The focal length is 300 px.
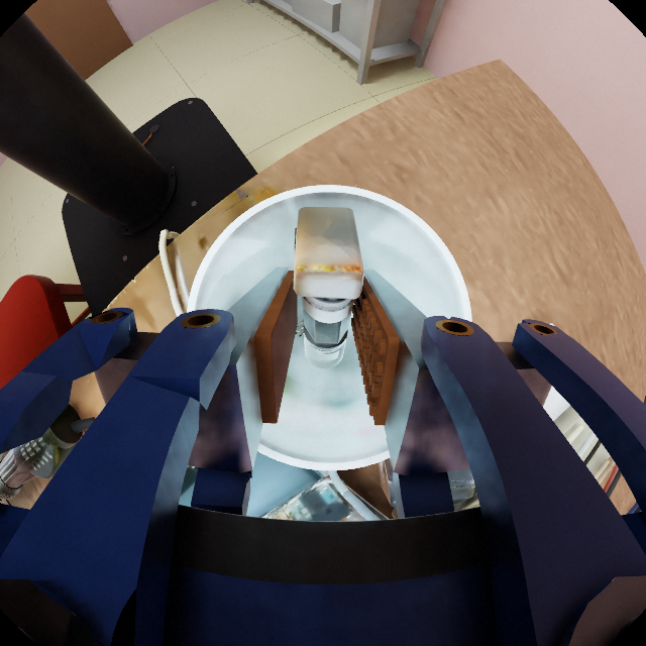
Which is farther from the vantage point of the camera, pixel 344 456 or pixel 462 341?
pixel 344 456

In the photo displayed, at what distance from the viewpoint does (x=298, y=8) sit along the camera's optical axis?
827mm

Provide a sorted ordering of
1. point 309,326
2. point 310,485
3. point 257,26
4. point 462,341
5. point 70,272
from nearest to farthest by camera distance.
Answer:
point 462,341 < point 309,326 < point 310,485 < point 70,272 < point 257,26

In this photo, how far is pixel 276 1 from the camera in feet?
2.879

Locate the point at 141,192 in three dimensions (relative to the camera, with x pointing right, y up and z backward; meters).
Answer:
(-0.346, 0.249, -0.456)

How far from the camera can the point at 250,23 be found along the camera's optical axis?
983 millimetres

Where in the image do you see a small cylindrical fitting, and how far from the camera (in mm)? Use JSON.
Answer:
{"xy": [320, 266], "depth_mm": 67}

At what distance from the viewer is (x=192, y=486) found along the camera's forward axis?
0.453 ft

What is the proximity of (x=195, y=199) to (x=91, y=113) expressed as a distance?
299mm

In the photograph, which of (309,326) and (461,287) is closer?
(461,287)

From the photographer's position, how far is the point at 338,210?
3.17 inches

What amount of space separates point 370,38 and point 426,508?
4.094 ft

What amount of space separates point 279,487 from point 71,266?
132.1cm

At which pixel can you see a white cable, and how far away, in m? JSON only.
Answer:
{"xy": [174, 298], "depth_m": 0.162}

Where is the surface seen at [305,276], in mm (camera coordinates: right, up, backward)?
(-4, 11, -68)

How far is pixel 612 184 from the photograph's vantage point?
1.904ft

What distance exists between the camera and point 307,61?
96.5 cm

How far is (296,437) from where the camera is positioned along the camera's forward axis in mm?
102

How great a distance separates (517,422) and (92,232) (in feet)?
2.636
